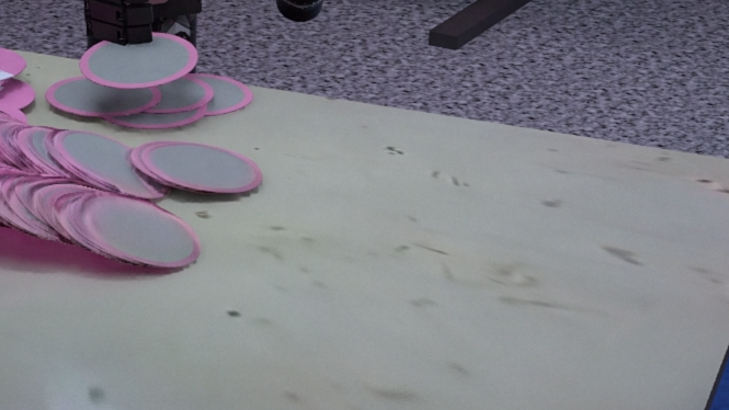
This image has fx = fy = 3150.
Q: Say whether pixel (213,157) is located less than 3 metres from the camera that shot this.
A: nope
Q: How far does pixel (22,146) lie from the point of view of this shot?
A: 4.1 metres
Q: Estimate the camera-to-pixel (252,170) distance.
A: 4.2 metres
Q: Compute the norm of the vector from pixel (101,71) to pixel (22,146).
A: 0.3 metres
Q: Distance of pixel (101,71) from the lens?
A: 4.4 metres
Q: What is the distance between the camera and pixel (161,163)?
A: 4.2 metres
